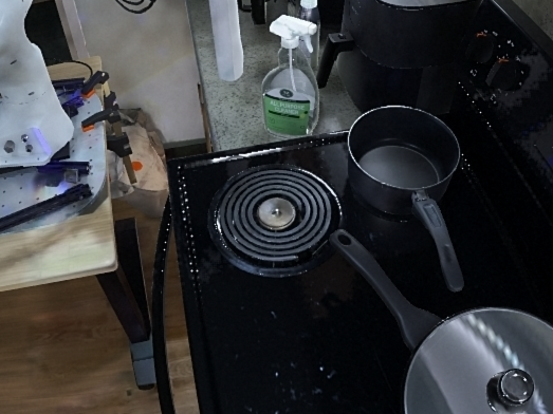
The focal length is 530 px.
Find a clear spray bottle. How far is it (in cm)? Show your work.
Location: (297, 78)
Opposite edges: (261, 92), (319, 92)
Span in pixels = 319 − 261 = 58 px
Real span ≈ 11.4 cm
Depth = focal length × real span / span in pixels = 530 × 11.4 / 58 = 104.2 cm
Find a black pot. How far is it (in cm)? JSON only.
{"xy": [387, 155], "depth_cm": 95.1}
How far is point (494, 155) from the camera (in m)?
0.876
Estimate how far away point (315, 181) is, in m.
0.938
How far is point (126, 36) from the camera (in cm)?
175.0
